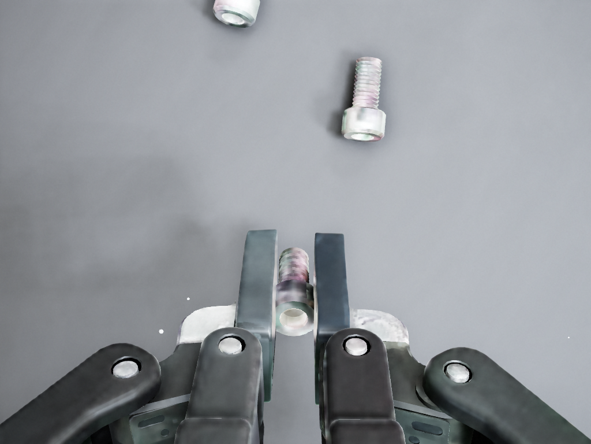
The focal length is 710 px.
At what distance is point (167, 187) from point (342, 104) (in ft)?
0.197

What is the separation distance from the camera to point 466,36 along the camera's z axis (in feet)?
0.723

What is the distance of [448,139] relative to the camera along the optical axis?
8.72 inches

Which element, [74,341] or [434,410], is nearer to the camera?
[434,410]

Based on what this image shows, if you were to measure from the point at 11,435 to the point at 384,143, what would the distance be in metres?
0.141

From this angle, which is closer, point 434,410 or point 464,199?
point 434,410

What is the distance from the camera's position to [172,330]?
0.726 ft

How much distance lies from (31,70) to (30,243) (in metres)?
0.053

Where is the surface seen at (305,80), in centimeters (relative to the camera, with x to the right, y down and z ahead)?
(0.3, -4.4, 21.9)

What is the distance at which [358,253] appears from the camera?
8.74 inches

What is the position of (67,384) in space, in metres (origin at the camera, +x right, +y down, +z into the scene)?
(-0.040, 0.029, 0.126)

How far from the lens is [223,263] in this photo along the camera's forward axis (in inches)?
8.70

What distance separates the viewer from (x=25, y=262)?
0.719 ft

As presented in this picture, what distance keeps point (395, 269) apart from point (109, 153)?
0.096m

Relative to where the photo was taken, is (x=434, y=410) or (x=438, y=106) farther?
(x=438, y=106)

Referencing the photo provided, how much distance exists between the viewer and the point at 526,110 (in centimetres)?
22.2

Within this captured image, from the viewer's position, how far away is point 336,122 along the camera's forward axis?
220 mm
